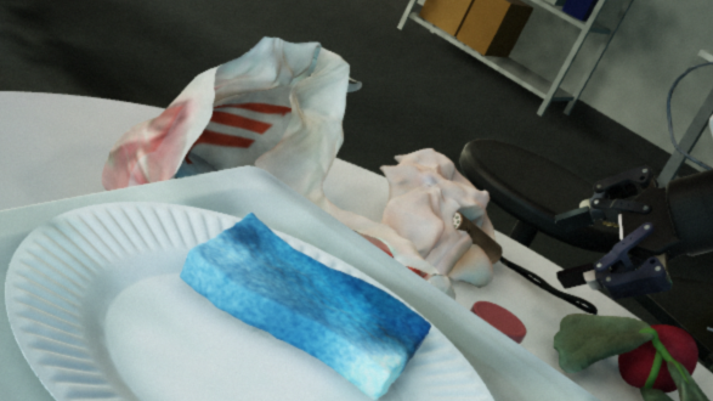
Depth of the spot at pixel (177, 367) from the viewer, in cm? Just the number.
41.3
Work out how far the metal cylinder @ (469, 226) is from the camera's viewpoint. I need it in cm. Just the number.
104.4
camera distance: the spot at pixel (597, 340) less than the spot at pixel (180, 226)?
No.
